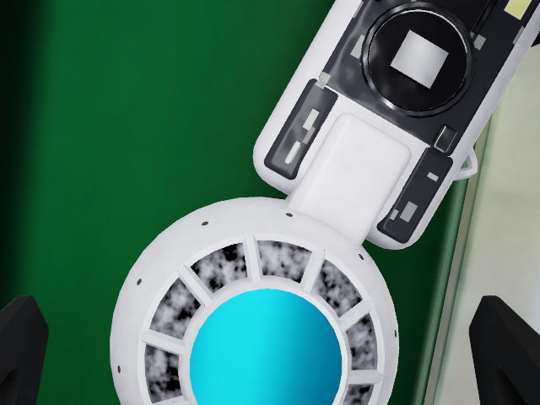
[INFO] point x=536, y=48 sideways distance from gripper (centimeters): 10.4 right
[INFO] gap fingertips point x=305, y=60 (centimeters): 5.8
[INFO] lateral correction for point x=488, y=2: right
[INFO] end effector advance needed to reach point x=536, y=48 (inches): 4.5
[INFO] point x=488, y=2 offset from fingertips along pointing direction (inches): 1.7
